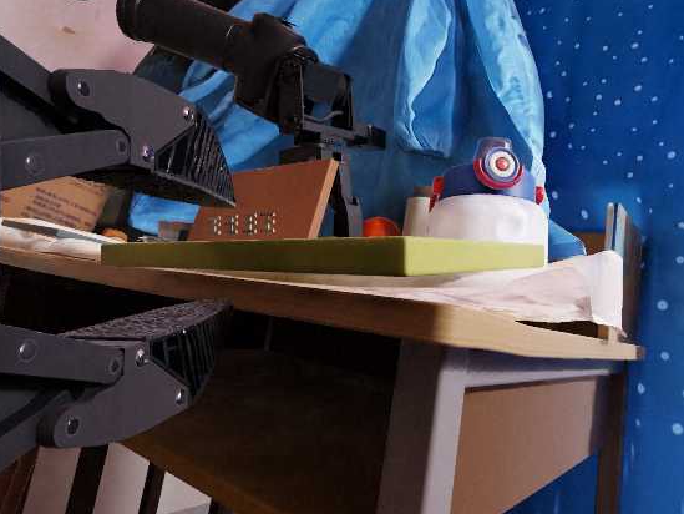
For my depth test, please say which of the spot at (446, 225) and the green book near (269, 256) is the farther object.
A: the green book near (269, 256) B: the spot at (446, 225)
-> B
For my depth test, please say which of the spot at (309, 145) and the spot at (143, 413) is the farther object.
A: the spot at (309, 145) B: the spot at (143, 413)
-> A
For my depth test, please say which of the spot at (490, 337) and the spot at (573, 417) is the farther object.
A: the spot at (490, 337) B: the spot at (573, 417)
-> B
For my depth test, please say which of the spot at (198, 371) and the spot at (237, 290) is the farther object.
A: the spot at (237, 290) B: the spot at (198, 371)
-> A
how far apart the spot at (309, 145) and the green book near (269, 256)
A: 43.9 centimetres B: 30.7 centimetres C: 21.4 centimetres
-> A
need distance the spot at (490, 337) to the spot at (198, 371)
A: 22.0 centimetres B: 5.3 centimetres C: 10.8 centimetres D: 2.6 centimetres
-> C
